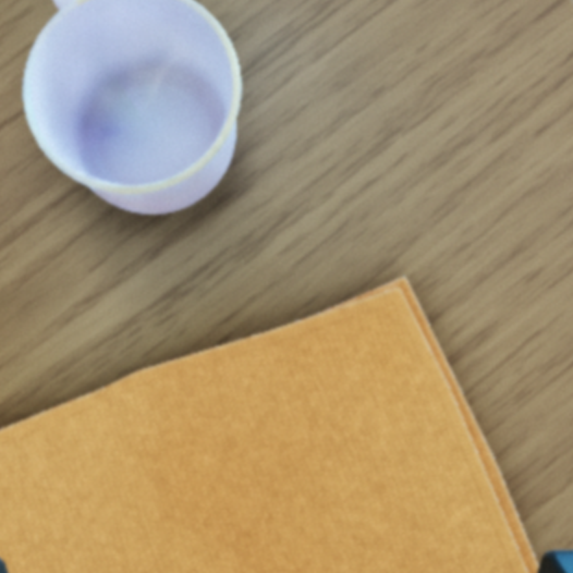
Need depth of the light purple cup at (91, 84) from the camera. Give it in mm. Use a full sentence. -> In camera coordinates, the light purple cup at (91, 84) has a depth of 192 millimeters.
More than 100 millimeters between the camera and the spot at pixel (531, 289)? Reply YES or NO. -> YES.
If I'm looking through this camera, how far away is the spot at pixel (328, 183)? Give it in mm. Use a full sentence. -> The spot at pixel (328, 183) sits 204 millimeters from the camera.
